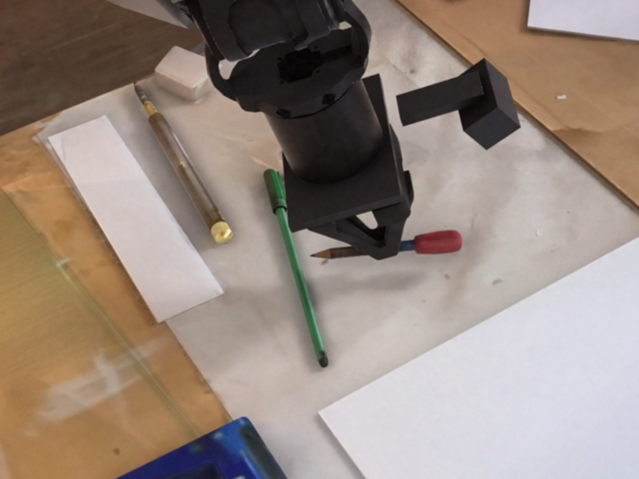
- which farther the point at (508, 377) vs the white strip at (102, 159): the white strip at (102, 159)
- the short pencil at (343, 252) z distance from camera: 29.1 inches
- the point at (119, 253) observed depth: 30.2 inches
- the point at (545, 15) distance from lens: 36.2 inches
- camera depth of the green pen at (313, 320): 28.4 inches
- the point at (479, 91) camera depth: 25.2 inches
